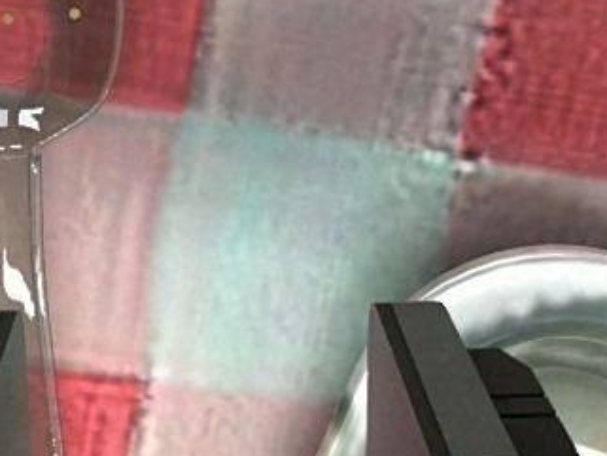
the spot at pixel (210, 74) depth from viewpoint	21.5cm
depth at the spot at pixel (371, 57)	21.6cm
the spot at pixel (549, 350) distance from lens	22.9cm
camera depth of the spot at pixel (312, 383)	23.2cm
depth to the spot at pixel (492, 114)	22.0cm
